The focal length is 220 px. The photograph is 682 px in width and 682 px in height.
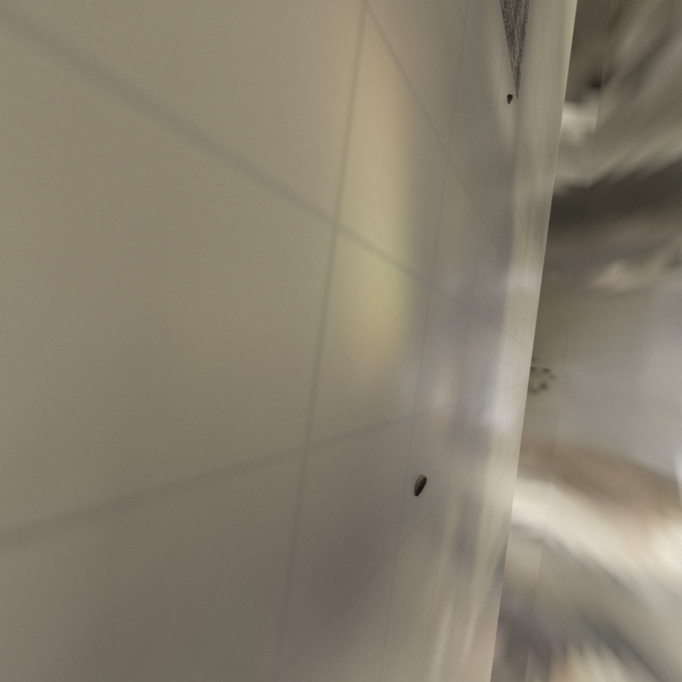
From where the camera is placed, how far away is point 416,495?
28.3 centimetres

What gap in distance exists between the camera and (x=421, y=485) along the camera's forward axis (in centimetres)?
28.5

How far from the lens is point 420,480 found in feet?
0.92
